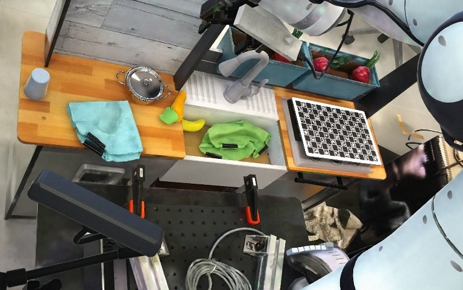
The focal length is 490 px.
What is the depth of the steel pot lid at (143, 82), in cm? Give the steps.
Actual size ≈ 10.0 cm
Opposite edges: (131, 70), (159, 98)
Apparent size = √((159 − 131)² + (98 − 70)²) = 40 px
Distance from the camera = focal length × actual size ÷ apparent size = 490 × 10.0 ÷ 40 = 122.5 cm
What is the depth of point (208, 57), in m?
1.33
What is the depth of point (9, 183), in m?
1.49
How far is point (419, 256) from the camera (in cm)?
46.8
